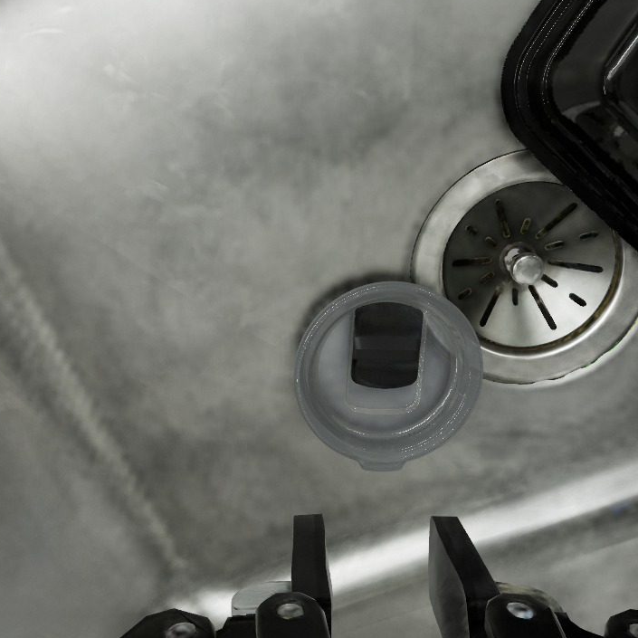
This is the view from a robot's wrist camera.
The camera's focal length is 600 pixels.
what's the real distance the spot at pixel (x=212, y=453) to the clear lid at (x=390, y=382)
Round it. Answer in a sentence. They're about 10 centimetres apart.
Estimate, in the real 3D scene, the distance from the spot at pixel (x=623, y=348) to the spot at pixel (x=517, y=343). Round it. Tell me briefly. About 5 centimetres, straight-line.
How far does the camera sit from the clear lid at (x=390, y=382)? Round it. Answer in a sentence. It's 29 centimetres away.
Depth of the spot at pixel (x=175, y=491) from the viewer? Round it. Tell me briefly. 33 centimetres from the camera.
The spot at pixel (x=459, y=513) — depth? Round it. Tell me briefly. Around 33 centimetres.
